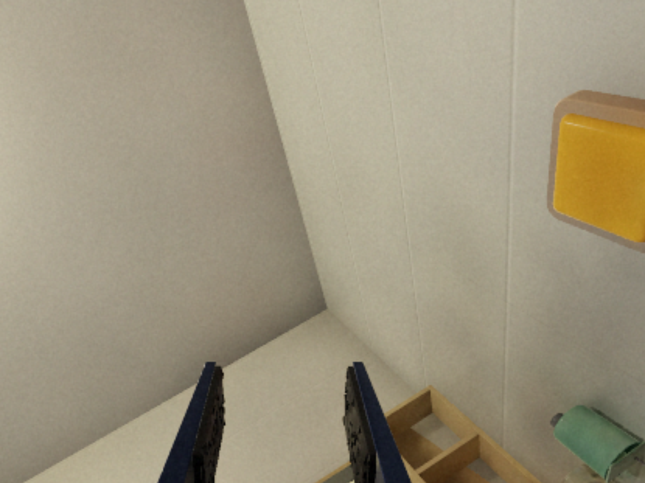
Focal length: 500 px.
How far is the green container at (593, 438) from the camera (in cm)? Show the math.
Real size ≈ 7.9 cm
Edges: (578, 457), (608, 420)
Size in the image = √((608 − 578)² + (457 − 420)²) = 48 px
Distance = focal length × real size ÷ size in the image = 500 × 7.9 ÷ 48 = 82.3 cm
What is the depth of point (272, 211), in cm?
169.7
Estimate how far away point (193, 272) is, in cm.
167.6
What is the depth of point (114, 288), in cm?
157.8
